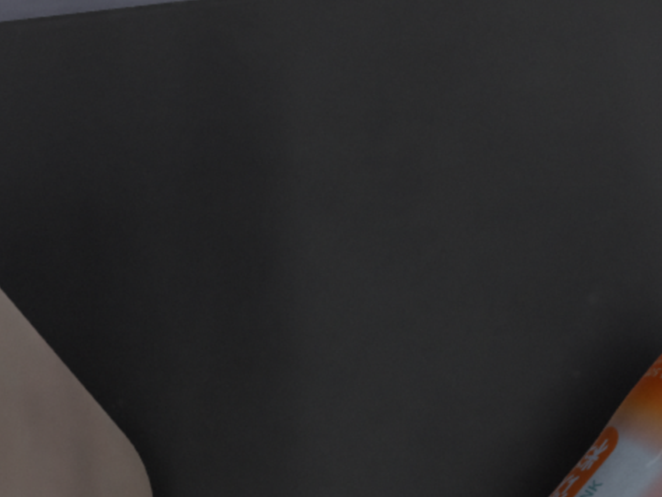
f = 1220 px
How much depth separates the point at <44, 483> from the point at <405, 269> (cm)? Answer: 18.2 cm
Depth of the point at <273, 94> from the viewer (cm)? Answer: 49.3 cm
Answer this for the image: the point at <465, 378> closer to the camera than the point at <23, 415>? True or false? Answer: false
Quick one: depth of the point at <500, 226> (cm)? Answer: 46.6 cm
Depth estimate for the point at <353, 149>, please. Use cm. Answer: 48.2 cm
